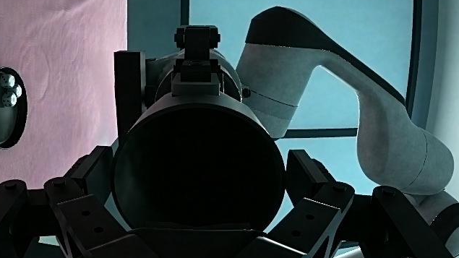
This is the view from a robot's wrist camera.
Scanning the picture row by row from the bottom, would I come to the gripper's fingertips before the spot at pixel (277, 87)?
Yes.
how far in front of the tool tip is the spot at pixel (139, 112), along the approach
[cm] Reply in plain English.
Projected onto the approach axis, the distance from the fingertips to the spot at pixel (139, 112) comes to 13 centimetres.
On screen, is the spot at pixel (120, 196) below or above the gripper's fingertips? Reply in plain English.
The spot at pixel (120, 196) appears below the gripper's fingertips in the photo.
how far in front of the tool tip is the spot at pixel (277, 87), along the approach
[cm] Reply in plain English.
Projected onto the approach axis, the distance from the fingertips to the spot at pixel (277, 87) comes to 21 centimetres.
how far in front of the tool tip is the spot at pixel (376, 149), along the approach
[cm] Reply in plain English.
Projected onto the approach axis, the distance from the fingertips to the spot at pixel (376, 149) comes to 22 centimetres.
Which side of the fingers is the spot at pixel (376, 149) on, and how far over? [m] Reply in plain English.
The off-center distance of the spot at pixel (376, 149) from the gripper centerline is 0.24 metres right.
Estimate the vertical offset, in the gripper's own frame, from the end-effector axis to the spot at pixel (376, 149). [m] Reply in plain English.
In the gripper frame, the vertical correction needed to align with the spot at pixel (376, 149) is 0.09 metres down.
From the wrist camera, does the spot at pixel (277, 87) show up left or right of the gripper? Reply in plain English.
To line up with the spot at pixel (277, 87), the gripper must shift right.
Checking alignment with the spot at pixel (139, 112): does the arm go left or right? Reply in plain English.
Measured against the claw, the spot at pixel (139, 112) lies left.
